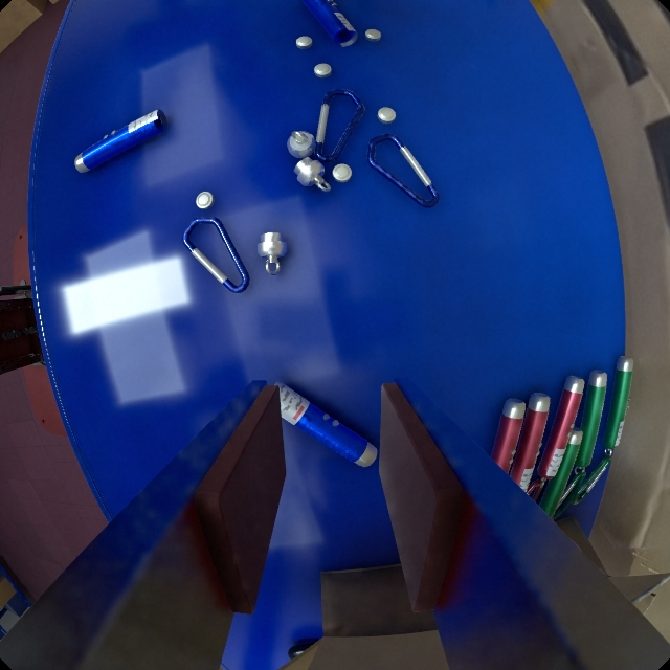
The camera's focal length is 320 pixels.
Input: Distance of the blue pen light at pixel column 294, row 412 from the lens? Round it. Tell me briefly.
Output: 6in or so.
Input: Could you estimate how far the blue carabiner clip at pixel column 317, row 150 is from the camera? Round it. Tell me briefly.
Output: Somewhere near 5in.
Input: Q: distance between the red pen light at pixel column 568, row 419 and the silver end cap at pixel column 267, row 246? Round it. Tell me briefly.
Output: Approximately 7in.
Input: Report the point-to-point distance between the blue carabiner clip at pixel column 317, row 150 and the green pen light at pixel column 596, row 384. Round it. Tell me briefly.
Output: They're about 8in apart.
